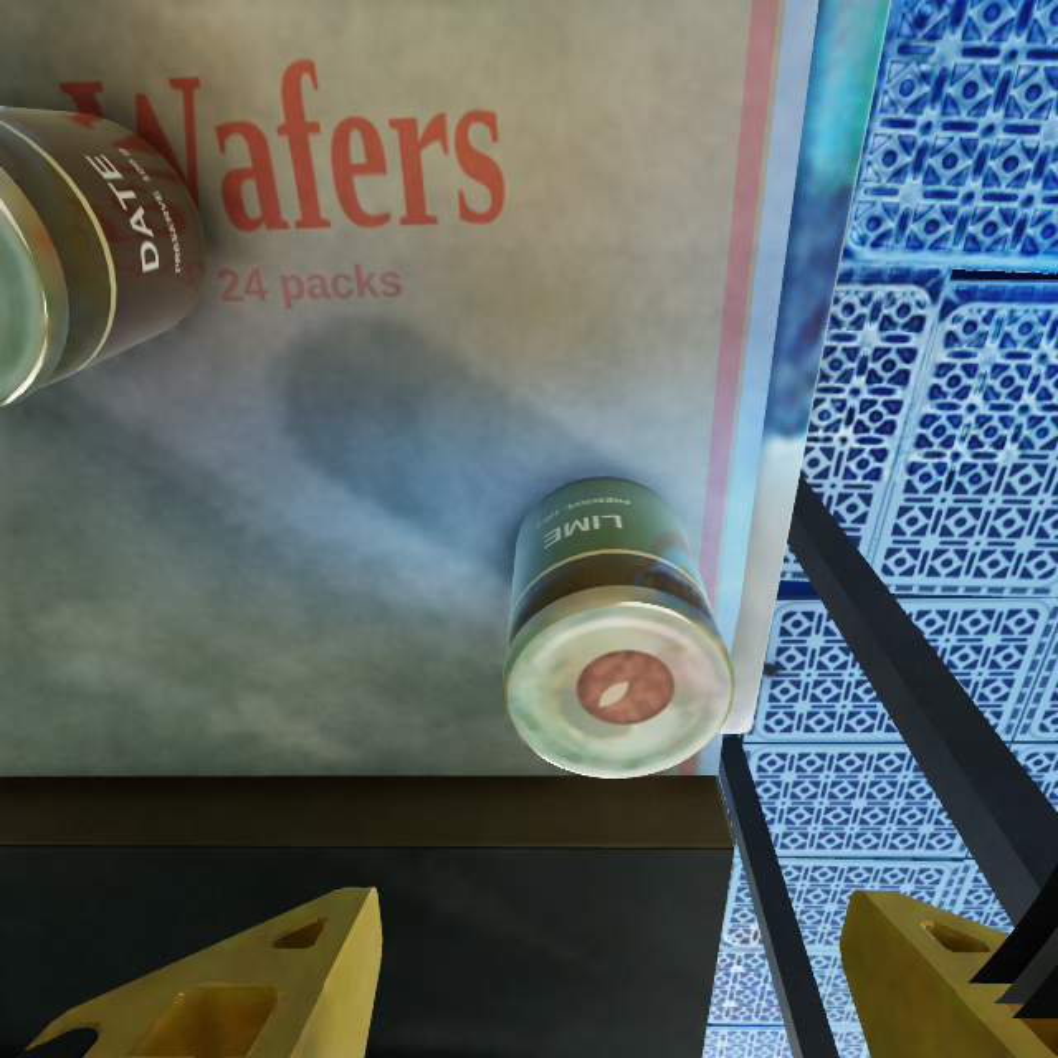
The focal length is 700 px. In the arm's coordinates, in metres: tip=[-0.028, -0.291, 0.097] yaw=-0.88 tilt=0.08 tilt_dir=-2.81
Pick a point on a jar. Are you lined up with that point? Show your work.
Jar: at (620, 691)
Going straight down, the gripper lands at: (591, 671)
Error right in the image ≈ 0.006 m
Error up in the image ≈ -0.005 m
Image right, in the arm's axes = (cos(yaw), sin(yaw)) = (cos(-0.88), sin(-0.88)) = (0.637, -0.771)
Image up, in the arm's axes = (-sin(yaw), cos(yaw)) = (0.771, 0.637)
Move = error right * image right + error up * image up = 0.006 * (0.637, -0.771) + (-0.005) * (0.771, 0.637) = (0.000, -0.008) m
New position = tip + move = (-0.028, -0.291) + (0.000, -0.008) = (-0.028, -0.299) m
Distance to move = sqrt(0.000^2 + (-0.008)^2) = 0.008 m
Lined up (within 0.02 m)? 0.008 < 0.02, so yes
